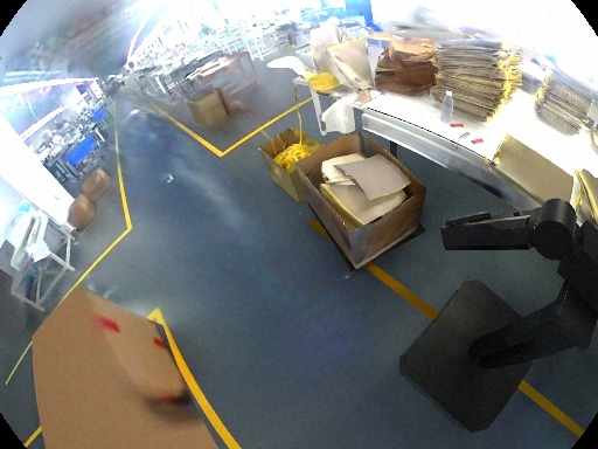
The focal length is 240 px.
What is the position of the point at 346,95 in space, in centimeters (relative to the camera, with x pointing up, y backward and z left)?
(84.7, -142.2, -31.0)

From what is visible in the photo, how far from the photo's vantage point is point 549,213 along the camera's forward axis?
354mm

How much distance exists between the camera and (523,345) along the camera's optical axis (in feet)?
1.661

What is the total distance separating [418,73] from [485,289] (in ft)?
4.276

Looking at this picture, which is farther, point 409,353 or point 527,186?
point 409,353

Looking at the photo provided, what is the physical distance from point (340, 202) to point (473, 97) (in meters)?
0.990

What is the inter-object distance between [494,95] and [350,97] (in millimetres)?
903

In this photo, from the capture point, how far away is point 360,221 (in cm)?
116.2

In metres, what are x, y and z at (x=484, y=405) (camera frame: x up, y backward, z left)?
(-0.813, -0.648, -0.834)

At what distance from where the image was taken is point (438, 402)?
74.0cm

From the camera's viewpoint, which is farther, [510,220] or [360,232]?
[360,232]

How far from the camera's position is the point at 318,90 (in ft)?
4.903

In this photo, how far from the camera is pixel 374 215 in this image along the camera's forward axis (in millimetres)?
1185

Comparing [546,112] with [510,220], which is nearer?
[510,220]

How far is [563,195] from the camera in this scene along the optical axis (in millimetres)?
595

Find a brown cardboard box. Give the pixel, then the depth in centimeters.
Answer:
[362,253], 129.3 centimeters

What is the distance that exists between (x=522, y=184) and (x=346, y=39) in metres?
1.489

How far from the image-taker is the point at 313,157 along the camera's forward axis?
1.497m
